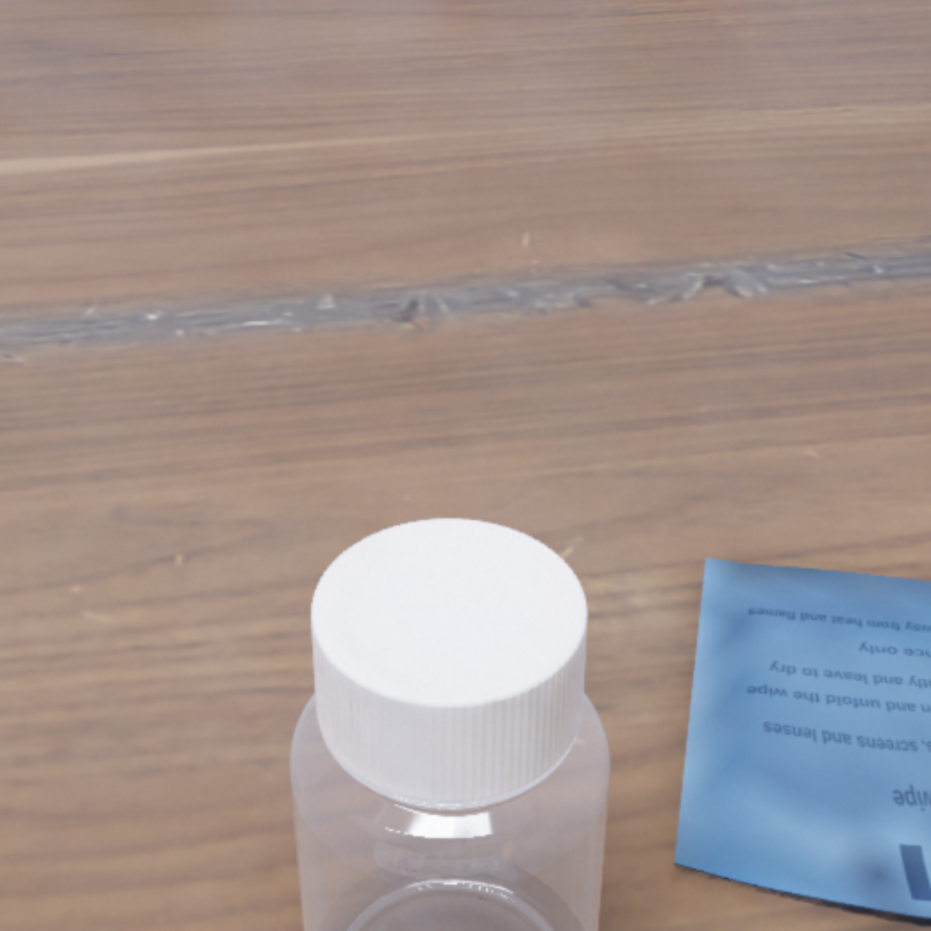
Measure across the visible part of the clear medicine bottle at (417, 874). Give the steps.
Real size ≈ 4.3 cm
Opposite edges: (298, 874), (601, 874)
Apparent size = 601 - 298 = 303 px
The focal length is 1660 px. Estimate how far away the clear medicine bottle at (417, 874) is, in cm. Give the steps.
Distance from the camera = focal length * real size / apparent size = 1660 * 4.3 / 303 = 23.6 cm
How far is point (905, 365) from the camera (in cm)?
41.0
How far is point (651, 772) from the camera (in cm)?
30.2
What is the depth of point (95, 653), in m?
0.331
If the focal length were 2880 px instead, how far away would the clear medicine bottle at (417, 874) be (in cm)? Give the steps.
Distance from the camera = focal length * real size / apparent size = 2880 * 4.3 / 303 = 40.9 cm
